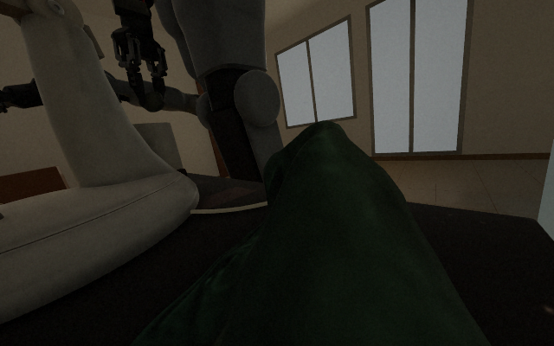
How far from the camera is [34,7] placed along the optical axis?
15.8 cm

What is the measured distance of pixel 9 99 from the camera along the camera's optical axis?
392 mm

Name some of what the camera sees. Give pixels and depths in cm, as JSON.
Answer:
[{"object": "white fan stand", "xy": [67, 64], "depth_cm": 17.2}]

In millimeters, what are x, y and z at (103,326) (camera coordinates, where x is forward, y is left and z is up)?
(87, 83, -73)

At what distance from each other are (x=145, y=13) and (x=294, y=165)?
320 mm

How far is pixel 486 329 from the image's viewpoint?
0.214 feet

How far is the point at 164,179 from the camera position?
0.226 m

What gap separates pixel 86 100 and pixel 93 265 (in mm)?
165

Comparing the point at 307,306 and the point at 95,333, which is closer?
the point at 307,306

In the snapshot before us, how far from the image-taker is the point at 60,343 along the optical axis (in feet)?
0.268

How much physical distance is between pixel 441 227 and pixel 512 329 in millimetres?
67

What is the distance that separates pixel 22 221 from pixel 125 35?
0.346 m

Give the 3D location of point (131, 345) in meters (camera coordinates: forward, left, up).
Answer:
(0.075, 0.060, -0.071)

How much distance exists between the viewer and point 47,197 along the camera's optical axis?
0.167 m

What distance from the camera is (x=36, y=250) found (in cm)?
11.4

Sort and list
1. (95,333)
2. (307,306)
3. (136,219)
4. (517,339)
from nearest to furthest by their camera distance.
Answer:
(307,306)
(517,339)
(95,333)
(136,219)

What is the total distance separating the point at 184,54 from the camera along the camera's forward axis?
0.668 meters

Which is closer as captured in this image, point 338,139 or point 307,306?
point 307,306
